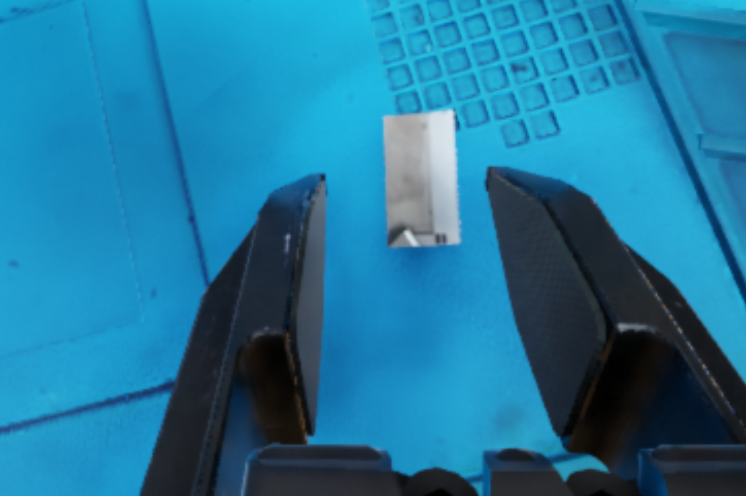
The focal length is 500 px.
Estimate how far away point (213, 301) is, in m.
0.075
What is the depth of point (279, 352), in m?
0.064
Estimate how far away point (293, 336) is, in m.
0.064
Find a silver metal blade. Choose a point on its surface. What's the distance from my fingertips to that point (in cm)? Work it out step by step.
Where the fingertips would meet: pixel (405, 178), depth ≈ 11.1 cm
Silver metal blade: pixel (429, 134), depth ≈ 13.3 cm
Ahead = object depth - fingertip depth = 13.3 - 11.1 = 2.2 cm
Right of the fingertips ≈ 1.0 cm
Down from the fingertips ≈ -1.2 cm
Distance = √(ahead² + right² + down²) = √(2.2² + 1.0² + (-1.2)²) = 2.7 cm
